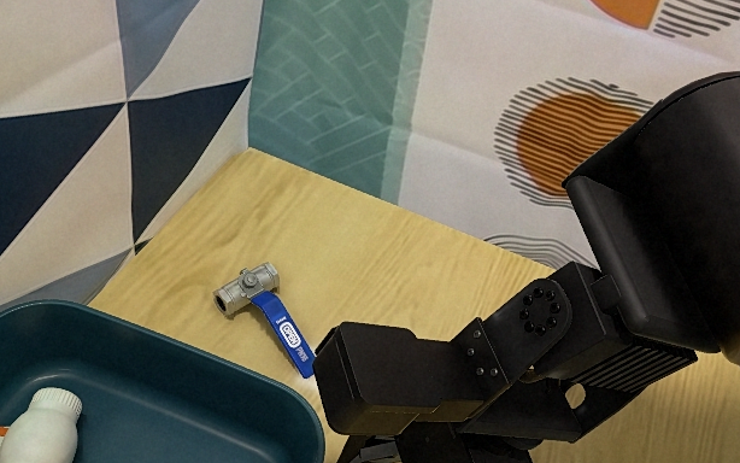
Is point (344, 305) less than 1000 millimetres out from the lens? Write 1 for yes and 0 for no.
1
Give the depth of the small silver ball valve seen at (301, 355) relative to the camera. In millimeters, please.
553 millimetres
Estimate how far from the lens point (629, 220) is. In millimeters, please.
366 millimetres
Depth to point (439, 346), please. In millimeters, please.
356 millimetres
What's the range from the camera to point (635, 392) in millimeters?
391 millimetres
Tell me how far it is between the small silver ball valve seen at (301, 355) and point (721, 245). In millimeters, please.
336 millimetres
